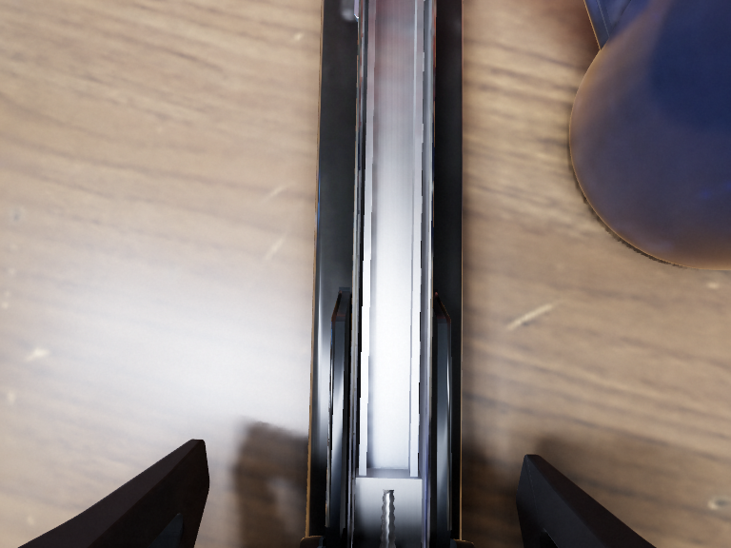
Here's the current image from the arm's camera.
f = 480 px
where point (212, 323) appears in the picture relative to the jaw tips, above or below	above
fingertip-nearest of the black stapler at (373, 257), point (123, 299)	black stapler at (373, 257)
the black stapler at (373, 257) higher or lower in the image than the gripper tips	higher
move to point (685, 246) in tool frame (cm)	right by 6.9; up by 4.7; forward by 1.7
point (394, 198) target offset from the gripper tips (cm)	right by 0.6; up by 5.7; forward by 1.6
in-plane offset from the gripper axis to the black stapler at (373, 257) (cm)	right by 0.2; up by 4.6
